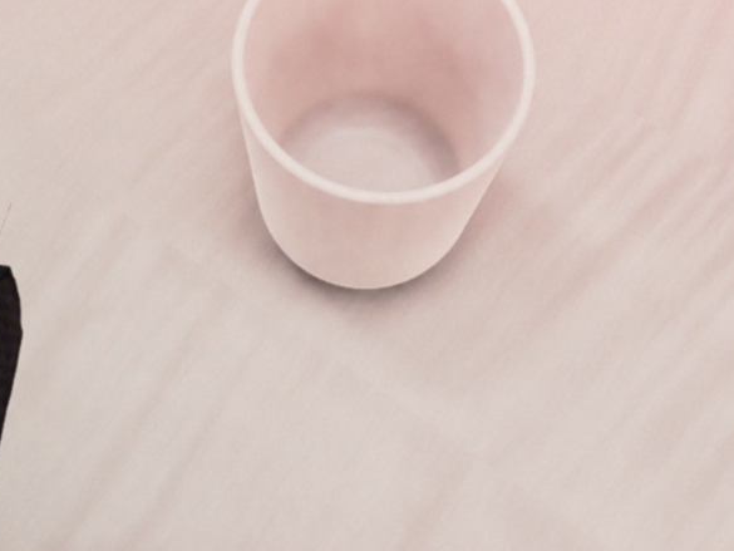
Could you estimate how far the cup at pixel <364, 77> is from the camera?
14.1 inches
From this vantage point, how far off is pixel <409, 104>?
14.5 inches
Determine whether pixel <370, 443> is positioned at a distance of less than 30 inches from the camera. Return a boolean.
true
